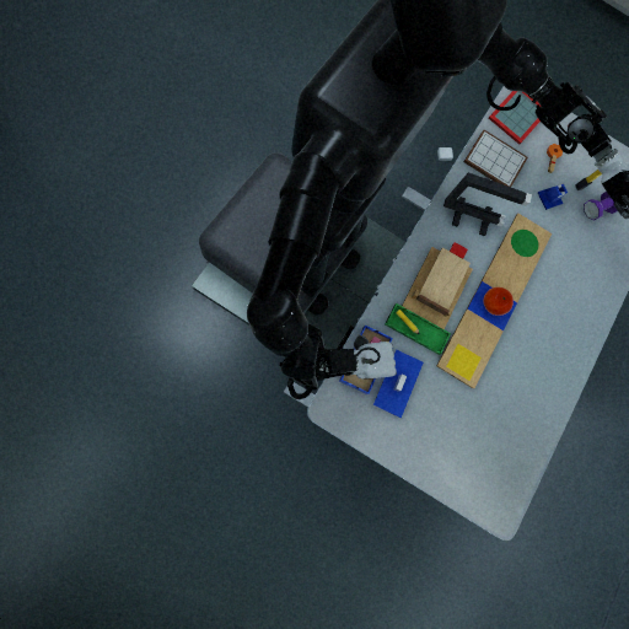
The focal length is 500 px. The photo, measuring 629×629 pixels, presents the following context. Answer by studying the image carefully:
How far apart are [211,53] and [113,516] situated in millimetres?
1892

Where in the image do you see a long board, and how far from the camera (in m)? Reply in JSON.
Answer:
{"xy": [460, 360], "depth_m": 1.278}

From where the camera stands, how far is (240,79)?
215.8cm

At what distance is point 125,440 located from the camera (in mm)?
1784

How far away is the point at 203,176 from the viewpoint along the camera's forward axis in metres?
2.039

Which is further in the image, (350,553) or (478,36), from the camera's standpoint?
(350,553)

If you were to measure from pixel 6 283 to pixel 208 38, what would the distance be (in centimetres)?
131.7

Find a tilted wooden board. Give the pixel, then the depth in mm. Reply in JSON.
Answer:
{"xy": [430, 288], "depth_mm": 1280}

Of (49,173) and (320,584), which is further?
(49,173)

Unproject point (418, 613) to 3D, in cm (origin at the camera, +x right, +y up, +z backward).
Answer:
(36.8, -106.2, -178.1)

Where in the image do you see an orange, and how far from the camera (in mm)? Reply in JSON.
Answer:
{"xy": [504, 302], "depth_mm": 1262}

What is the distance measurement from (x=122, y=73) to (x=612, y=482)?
258.8cm

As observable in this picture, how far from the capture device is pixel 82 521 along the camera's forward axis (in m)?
1.711

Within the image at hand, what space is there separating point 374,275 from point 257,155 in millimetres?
702

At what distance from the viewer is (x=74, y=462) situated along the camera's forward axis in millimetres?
1748

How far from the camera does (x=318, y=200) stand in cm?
83.7

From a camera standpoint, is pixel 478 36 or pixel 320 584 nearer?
pixel 478 36

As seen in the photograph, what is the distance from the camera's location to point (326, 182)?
2.779 ft

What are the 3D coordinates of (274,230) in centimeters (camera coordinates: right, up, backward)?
(-6.7, 14.0, -83.7)

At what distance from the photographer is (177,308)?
1.909 m
